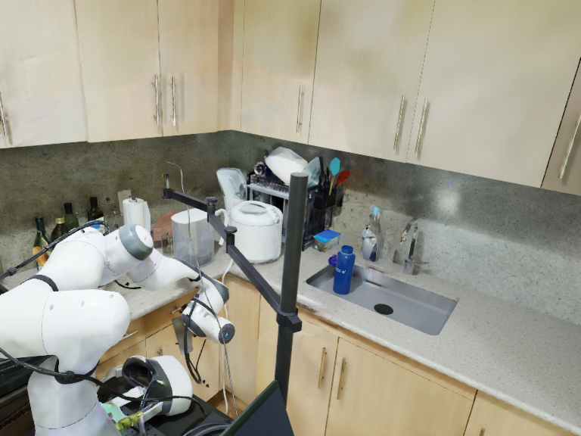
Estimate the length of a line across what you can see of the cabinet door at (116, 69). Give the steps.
Actual span ≈ 31.2 cm
Edge pixels: (81, 71), (159, 68)
Span in pixels = sqrt((159 - 81)^2 + (71 - 68)^2) = 78 px
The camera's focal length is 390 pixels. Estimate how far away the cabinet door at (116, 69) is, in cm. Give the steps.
Depth = focal length * actual span / span in pixels = 390 * 31.2 / 78 = 156.0 cm
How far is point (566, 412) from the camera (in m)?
1.146
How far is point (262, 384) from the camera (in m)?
1.890
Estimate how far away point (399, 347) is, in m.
1.370
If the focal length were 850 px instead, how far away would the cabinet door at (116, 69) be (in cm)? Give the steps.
Depth = focal length * actual span / span in pixels = 850 * 31.2 / 78 = 340.0 cm
